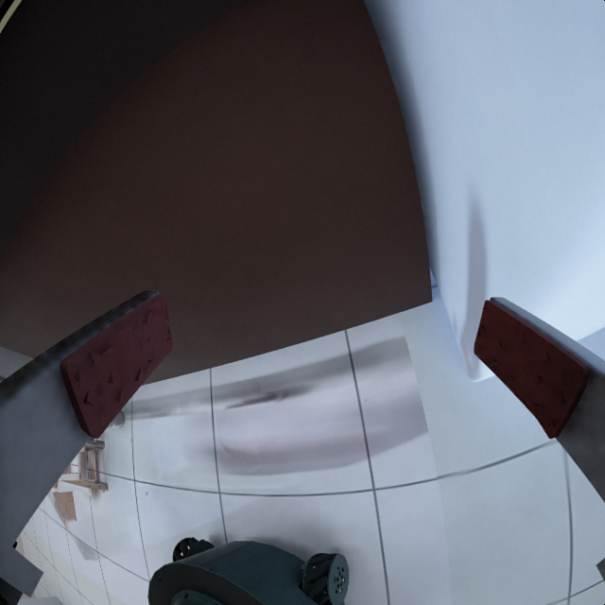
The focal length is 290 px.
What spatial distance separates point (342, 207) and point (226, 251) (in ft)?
0.593

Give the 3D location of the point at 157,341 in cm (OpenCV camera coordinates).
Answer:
(-3.7, 1.0, 6.9)

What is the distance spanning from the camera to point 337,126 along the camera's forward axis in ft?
0.871

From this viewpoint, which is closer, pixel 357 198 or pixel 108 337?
pixel 108 337

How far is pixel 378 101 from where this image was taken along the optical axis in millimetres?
241

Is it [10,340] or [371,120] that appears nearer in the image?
[371,120]

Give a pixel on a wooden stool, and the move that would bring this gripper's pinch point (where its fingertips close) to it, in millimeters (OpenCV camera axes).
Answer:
[67,484], offset (-995, 760, 712)

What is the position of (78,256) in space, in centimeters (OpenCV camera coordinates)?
(-34.6, -7.1, 36.0)

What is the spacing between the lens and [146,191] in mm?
296

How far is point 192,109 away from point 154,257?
9.67 inches

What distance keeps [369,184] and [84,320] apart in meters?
0.629

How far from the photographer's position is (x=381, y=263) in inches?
20.14

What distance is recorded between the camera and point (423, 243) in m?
0.472

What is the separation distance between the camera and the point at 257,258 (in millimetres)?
450

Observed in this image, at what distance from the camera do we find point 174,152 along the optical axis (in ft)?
0.856

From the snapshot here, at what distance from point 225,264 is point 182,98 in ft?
0.892

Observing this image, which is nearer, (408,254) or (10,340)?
(408,254)

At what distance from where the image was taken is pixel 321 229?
41.1cm
